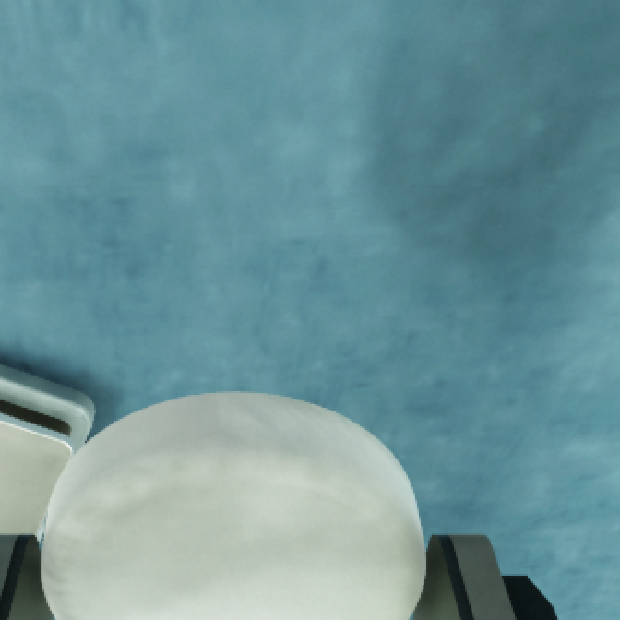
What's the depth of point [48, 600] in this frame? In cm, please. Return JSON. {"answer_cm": 10.7}
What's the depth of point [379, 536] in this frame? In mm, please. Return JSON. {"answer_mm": 104}
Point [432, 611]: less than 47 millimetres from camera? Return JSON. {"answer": false}
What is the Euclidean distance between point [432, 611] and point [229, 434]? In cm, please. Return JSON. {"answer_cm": 3.8}
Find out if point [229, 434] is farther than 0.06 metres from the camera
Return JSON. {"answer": true}
